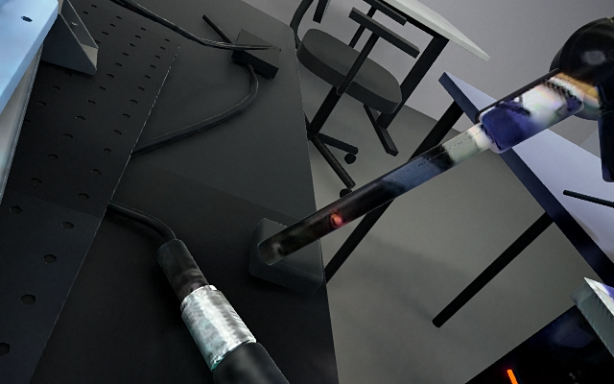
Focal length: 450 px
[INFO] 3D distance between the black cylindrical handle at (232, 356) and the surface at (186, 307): 37 mm
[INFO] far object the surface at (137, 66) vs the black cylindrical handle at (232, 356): The surface at (137, 66)
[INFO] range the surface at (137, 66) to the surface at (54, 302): 265 mm
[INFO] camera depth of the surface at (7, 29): 246 mm
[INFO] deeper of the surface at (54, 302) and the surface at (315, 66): The surface at (315, 66)
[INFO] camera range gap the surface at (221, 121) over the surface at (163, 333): 201 mm
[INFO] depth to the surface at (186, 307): 231 mm
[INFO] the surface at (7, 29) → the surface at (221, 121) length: 208 mm
